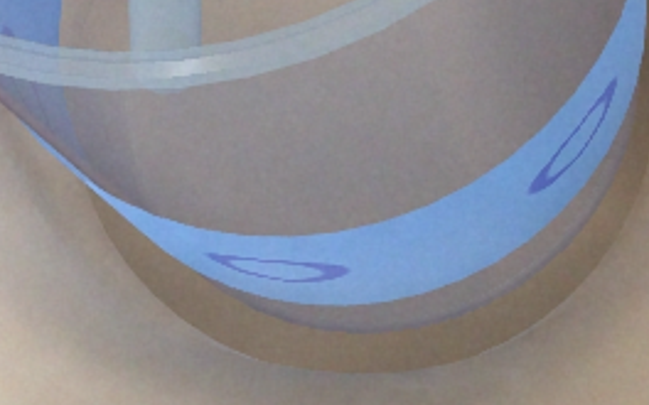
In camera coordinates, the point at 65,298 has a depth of 648 millimeters.
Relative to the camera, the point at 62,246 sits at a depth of 653 millimeters.
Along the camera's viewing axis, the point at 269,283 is 642 millimeters out.
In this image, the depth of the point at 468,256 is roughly 641 millimeters.
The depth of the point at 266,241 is 618 millimeters.
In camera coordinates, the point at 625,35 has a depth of 627 millimeters.
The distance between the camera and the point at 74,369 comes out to 643 millimeters.
